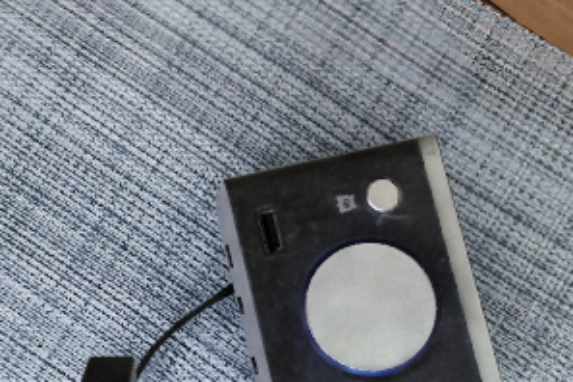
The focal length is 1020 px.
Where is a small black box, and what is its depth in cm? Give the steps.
Pixel: (365, 305)
Edge pixels: (245, 339), (476, 283)
Size in the image = √((476 - 245)² + (339 - 283)²) = 238 px
Real size ≈ 7.8 cm
Depth = focal length · real size / size in the image = 1020 · 7.8 / 238 = 33.4 cm
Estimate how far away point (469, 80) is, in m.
0.390
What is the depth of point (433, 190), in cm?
31.5
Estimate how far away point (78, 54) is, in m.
0.390
